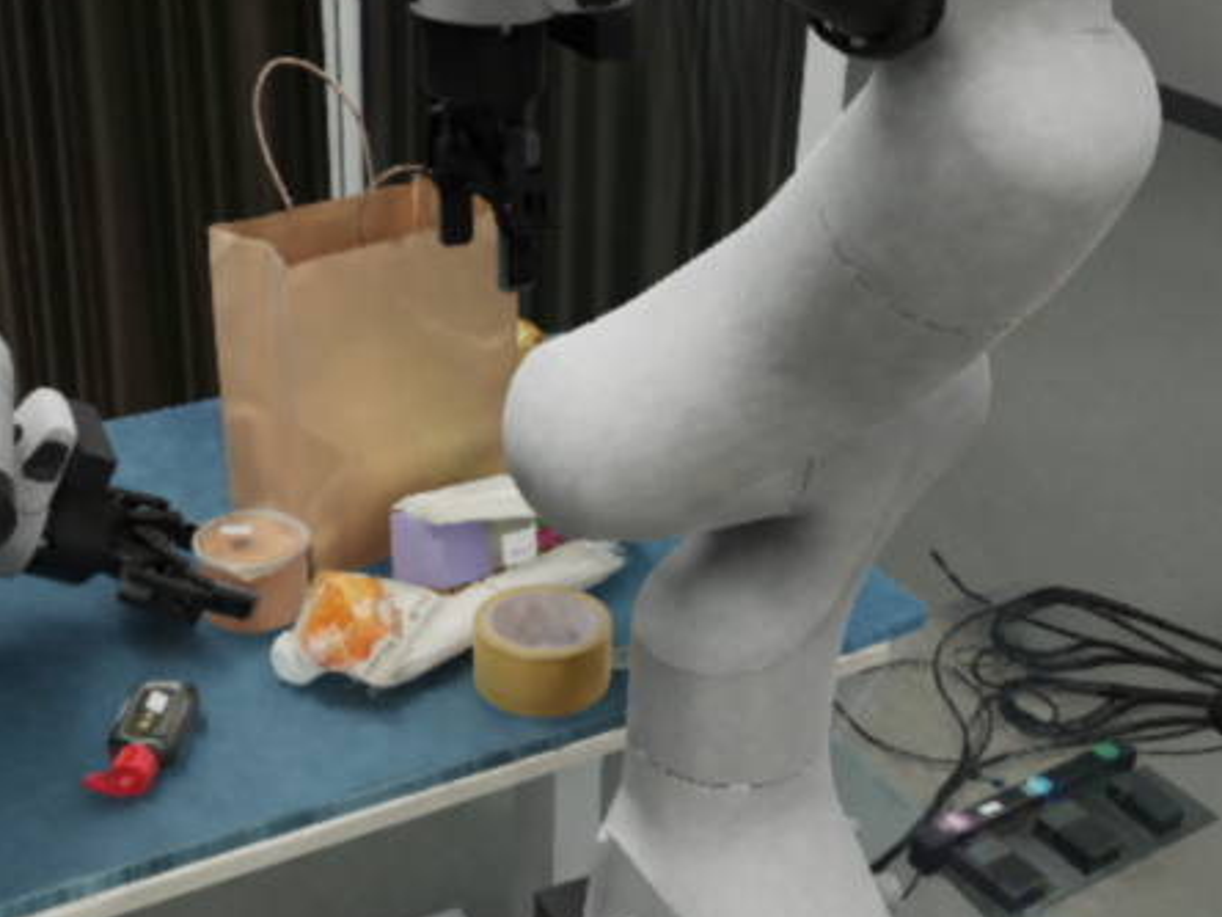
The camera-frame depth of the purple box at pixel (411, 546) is 1.35 meters.
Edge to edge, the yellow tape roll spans 0.10 meters.
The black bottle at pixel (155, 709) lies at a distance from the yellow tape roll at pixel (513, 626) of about 0.26 meters.
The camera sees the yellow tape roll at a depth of 1.32 meters.
